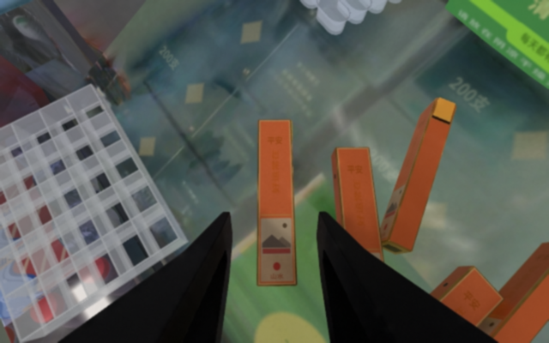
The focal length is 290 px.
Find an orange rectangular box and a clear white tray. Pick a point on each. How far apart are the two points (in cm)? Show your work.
Orange rectangular box: at (271, 228), depth: about 13.2 cm
Clear white tray: at (54, 290), depth: about 12.4 cm
Offset in the image plane: about 9.6 cm
Depth offset = 13.2 - 12.4 = 0.8 cm
Distance = sqrt(offset in the image plane^2 + depth offset^2) = sqrt(9.6^2 + 0.8^2) = 9.6 cm
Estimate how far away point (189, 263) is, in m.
0.07
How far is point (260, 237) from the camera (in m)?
0.13
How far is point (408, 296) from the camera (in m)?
0.06
